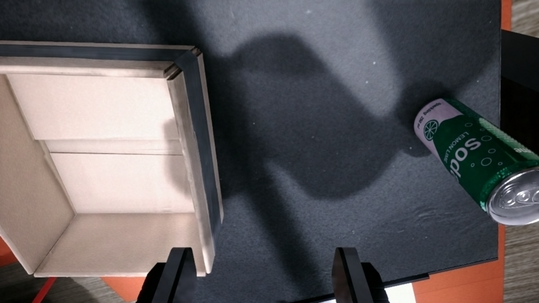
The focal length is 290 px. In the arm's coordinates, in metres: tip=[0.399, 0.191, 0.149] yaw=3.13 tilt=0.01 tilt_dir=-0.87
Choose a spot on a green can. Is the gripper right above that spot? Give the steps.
Green can: at (481, 156)
Going straight down, the gripper lands at: (269, 87)
Offset right in the image ≈ 0.159 m
Offset up in the image ≈ -0.017 m
Image right, in the arm's axes = (cos(yaw), sin(yaw)) = (cos(3.13), sin(3.13)) = (-1.000, 0.012)
Image up, in the arm's axes = (-sin(yaw), cos(yaw)) = (-0.012, -1.000)
Move = offset right × image right + offset up × image up = 0.159 × (-1.000, 0.012) + (-0.017) × (-0.012, -1.000) = (-0.159, 0.019) m
Target = tip + move = (0.399, 0.191) + (-0.159, 0.019) = (0.240, 0.210) m
Length of the move = √((-0.159)² + 0.019²) = 0.160 m
Lined up (within 0.02 m)? 0.160 ≥ 0.02, so no
